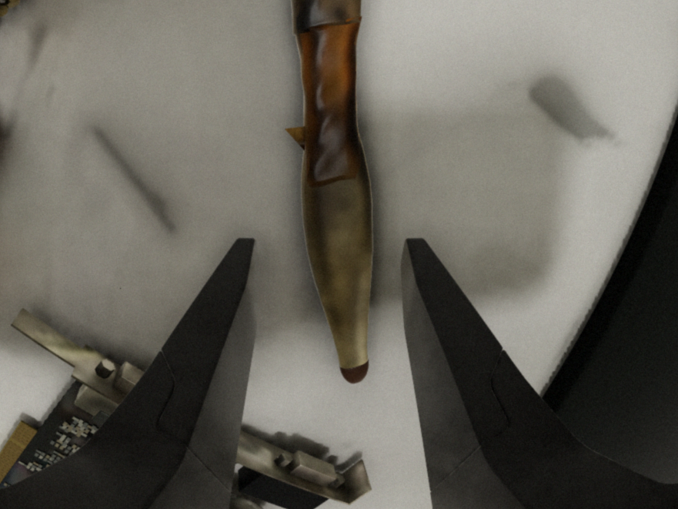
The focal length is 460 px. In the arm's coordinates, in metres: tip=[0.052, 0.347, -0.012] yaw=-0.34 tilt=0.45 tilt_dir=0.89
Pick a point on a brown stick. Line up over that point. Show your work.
Brown stick: pixel (340, 192)
Spot straight below the gripper: (322, 234)
Error right in the image ≈ 0.004 m
Error up in the image ≈ 0.011 m
Image right, in the arm's axes = (cos(yaw), sin(yaw)) = (cos(-0.34), sin(-0.34)) = (0.943, -0.333)
Image up, in the arm's axes = (-sin(yaw), cos(yaw)) = (0.333, 0.943)
Move = error right · image right + error up · image up = 0.004 · (0.943, -0.333) + 0.011 · (0.333, 0.943) = (0.007, 0.009) m
Target = tip + move = (0.052, 0.347) + (0.007, 0.009) = (0.059, 0.356) m
Length of the move = √(0.007² + 0.009²) = 0.011 m
Lined up to begin with (within 0.02 m)? 0.011 < 0.02, so yes
